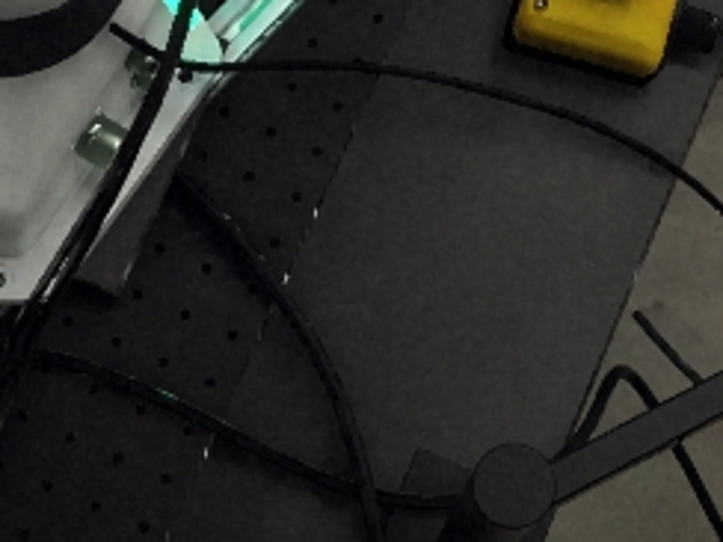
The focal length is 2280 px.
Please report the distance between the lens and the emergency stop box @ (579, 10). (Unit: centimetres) 110.9
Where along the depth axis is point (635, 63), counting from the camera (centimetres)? 111.9
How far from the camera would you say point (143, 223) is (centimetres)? 111.0
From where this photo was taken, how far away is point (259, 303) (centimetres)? 113.2
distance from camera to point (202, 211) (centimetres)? 112.3
